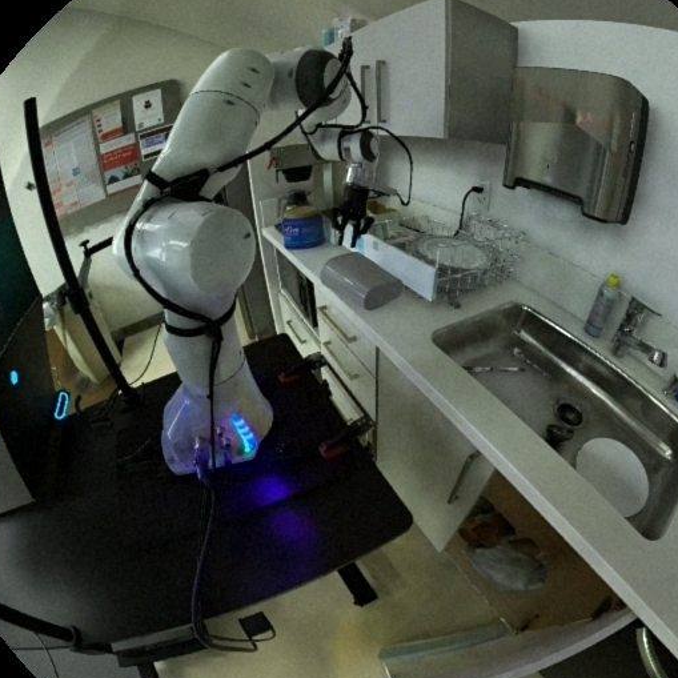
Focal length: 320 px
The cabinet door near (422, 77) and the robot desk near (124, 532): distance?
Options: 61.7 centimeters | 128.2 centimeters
128.2 centimeters

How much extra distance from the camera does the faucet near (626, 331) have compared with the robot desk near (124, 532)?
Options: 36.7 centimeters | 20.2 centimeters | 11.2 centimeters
20.2 centimeters

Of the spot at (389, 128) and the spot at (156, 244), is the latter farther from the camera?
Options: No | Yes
No

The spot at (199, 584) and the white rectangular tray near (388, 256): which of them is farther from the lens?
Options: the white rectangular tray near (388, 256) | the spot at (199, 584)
the white rectangular tray near (388, 256)

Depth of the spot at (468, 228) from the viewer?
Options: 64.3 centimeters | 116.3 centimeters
116.3 centimeters

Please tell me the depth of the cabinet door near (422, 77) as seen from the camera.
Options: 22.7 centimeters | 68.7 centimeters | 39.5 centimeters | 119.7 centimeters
68.7 centimeters

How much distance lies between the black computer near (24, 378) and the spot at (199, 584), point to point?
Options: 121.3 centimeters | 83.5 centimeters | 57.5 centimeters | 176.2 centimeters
57.5 centimeters

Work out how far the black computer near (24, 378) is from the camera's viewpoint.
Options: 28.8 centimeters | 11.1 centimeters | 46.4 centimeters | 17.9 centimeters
46.4 centimeters

